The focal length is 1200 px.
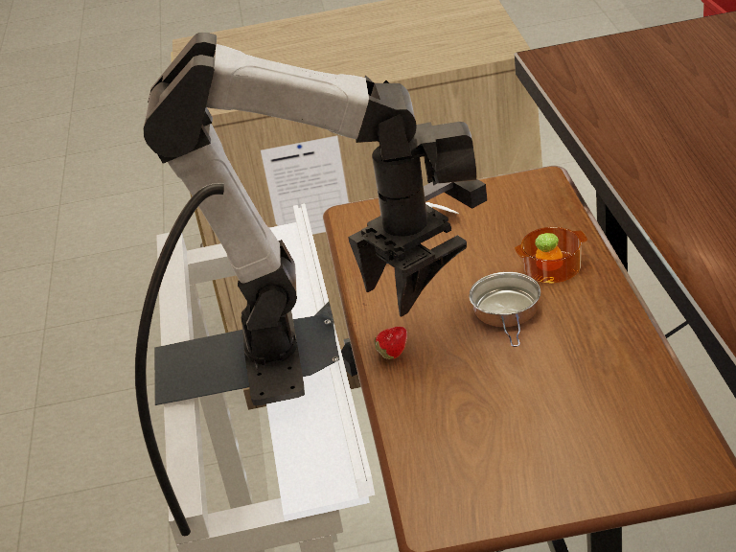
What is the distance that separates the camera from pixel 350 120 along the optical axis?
1.375 m

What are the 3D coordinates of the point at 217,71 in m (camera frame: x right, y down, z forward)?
(-0.168, -0.227, 1.328)

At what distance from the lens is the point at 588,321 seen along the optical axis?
5.215ft

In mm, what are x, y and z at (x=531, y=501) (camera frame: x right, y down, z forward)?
(183, 253, 1343)

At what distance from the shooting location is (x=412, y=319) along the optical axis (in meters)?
1.643

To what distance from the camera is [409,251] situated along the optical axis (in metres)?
1.482

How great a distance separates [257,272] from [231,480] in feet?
2.547

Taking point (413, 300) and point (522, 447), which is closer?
point (522, 447)

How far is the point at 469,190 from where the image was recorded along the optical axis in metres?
1.484

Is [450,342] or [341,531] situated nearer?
[341,531]

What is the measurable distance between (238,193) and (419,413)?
0.352 m

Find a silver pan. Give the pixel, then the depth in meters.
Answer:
[504, 305], 1.641 meters

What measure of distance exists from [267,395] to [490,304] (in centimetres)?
34.1

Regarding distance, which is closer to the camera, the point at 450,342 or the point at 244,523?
the point at 244,523

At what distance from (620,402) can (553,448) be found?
111 mm

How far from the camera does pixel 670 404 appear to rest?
144.0cm

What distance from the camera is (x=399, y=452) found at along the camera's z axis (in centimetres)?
143.5

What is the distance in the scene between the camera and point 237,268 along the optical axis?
4.869ft
